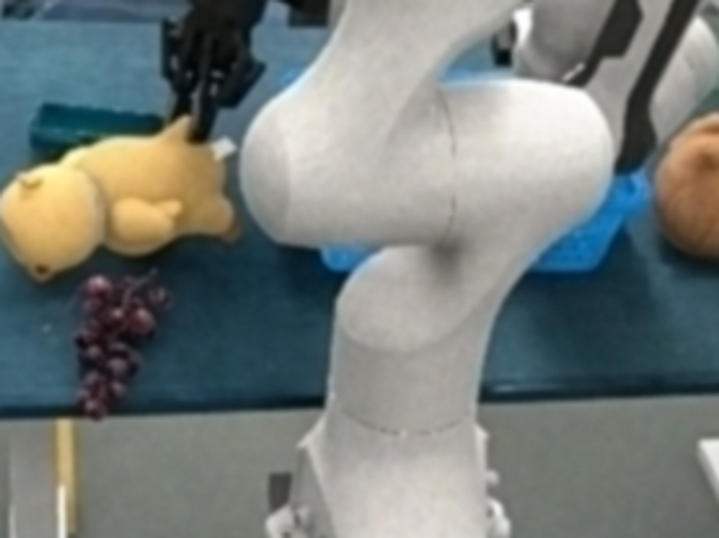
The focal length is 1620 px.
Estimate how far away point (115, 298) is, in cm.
149.6
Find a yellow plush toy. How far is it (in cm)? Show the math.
Position in the image: (76, 203)
Opposite edges: (106, 139), (130, 255)
Size in the image = √((130 − 106)² + (255 − 139)²) = 118 px
True size ≈ 11.1 cm
Distance = focal length × true size ÷ size in the image = 1620 × 11.1 ÷ 118 = 152.4 cm
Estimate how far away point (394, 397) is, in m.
1.14
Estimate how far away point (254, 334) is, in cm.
147.7
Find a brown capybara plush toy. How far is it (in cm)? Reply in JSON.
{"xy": [704, 172], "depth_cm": 162.6}
